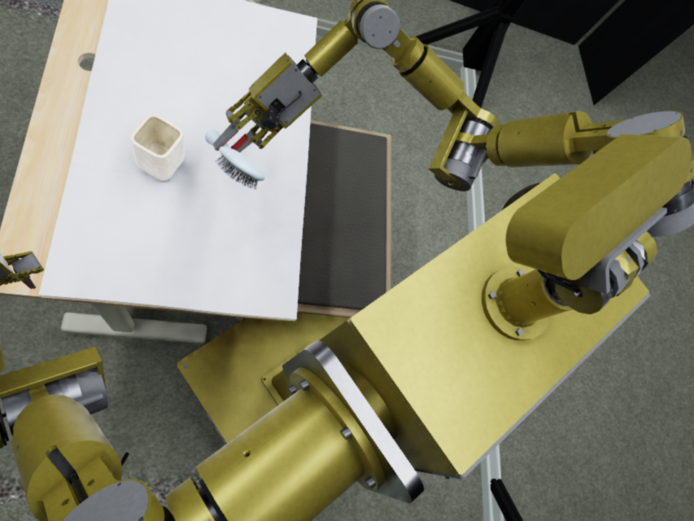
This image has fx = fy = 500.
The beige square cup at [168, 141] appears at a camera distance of 106.1 cm.
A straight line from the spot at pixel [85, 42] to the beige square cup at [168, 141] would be 33.3 cm long.
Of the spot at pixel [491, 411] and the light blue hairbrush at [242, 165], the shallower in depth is the spot at pixel [491, 411].
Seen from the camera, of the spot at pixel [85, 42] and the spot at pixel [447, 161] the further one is the spot at pixel [85, 42].
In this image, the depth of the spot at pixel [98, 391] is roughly 65.6 cm.
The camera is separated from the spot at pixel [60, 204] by 98.9 cm.
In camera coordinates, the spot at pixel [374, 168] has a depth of 149.2 cm.
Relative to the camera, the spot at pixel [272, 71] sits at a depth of 88.9 cm.
